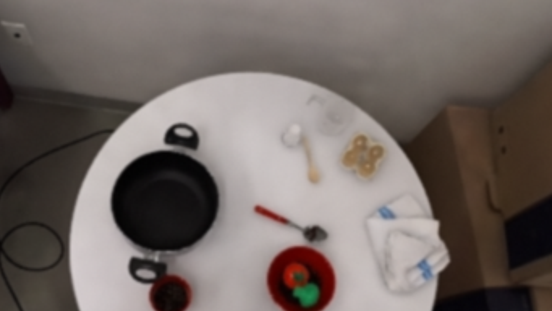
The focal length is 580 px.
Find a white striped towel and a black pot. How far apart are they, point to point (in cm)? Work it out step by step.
White striped towel: at (399, 247), depth ≈ 144.1 cm
Black pot: at (162, 185), depth ≈ 143.6 cm
Offset across the image ≈ 60.3 cm
Depth offset = 144.1 - 143.6 = 0.5 cm
Distance = √(offset across the image² + depth offset²) = √(60.3² + 0.5²) = 60.3 cm
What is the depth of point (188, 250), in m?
1.319
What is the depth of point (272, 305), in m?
1.377
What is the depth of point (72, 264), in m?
1.343
